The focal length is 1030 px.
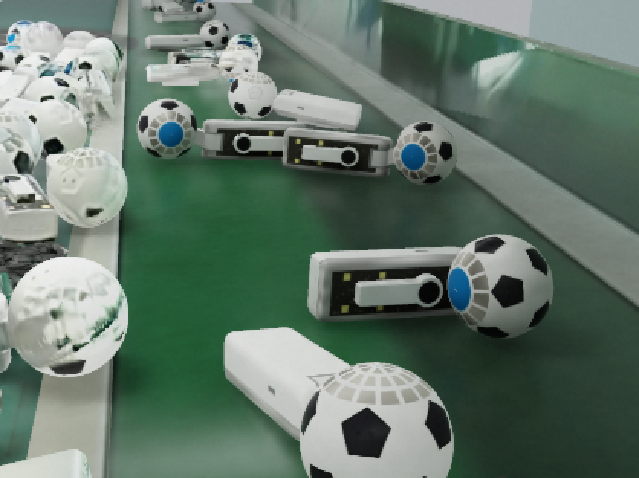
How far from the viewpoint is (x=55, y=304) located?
517 millimetres

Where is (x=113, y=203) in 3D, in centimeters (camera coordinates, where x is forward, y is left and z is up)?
(80.1, 16.2, 2.8)

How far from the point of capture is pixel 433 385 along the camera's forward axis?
1.903ft

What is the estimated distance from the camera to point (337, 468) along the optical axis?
415 millimetres

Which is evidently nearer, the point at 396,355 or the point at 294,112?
the point at 396,355

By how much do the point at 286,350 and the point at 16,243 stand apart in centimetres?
31.1

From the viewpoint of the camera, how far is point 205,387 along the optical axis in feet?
1.819

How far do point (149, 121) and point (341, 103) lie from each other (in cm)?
34.7

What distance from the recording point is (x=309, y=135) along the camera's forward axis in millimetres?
1056

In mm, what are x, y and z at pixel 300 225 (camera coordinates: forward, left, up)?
(872, 17, 12)

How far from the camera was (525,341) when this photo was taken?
65.5 cm

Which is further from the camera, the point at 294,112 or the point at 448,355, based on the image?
the point at 294,112

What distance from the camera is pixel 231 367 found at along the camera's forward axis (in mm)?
548

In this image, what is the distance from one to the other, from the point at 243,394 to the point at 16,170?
0.398 meters

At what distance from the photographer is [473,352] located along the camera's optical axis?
631 millimetres

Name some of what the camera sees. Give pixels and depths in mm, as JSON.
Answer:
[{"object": "white toy", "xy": [511, 297], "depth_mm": 620}]

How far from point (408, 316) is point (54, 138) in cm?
47.9

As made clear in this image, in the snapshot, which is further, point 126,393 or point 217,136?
point 217,136
